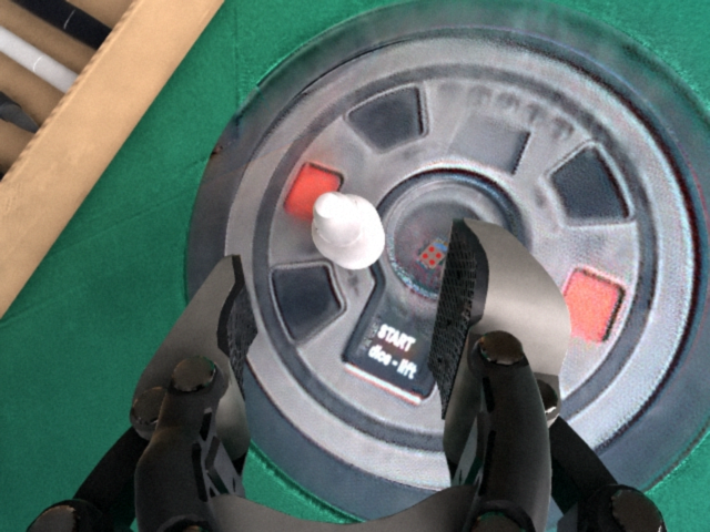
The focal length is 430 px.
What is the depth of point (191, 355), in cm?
9.6
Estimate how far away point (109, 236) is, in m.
0.211
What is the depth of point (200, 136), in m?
0.212
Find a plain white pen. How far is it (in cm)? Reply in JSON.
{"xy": [40, 62], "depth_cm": 21.5}
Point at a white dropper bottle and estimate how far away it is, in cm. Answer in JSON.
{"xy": [337, 233], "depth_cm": 13.5}
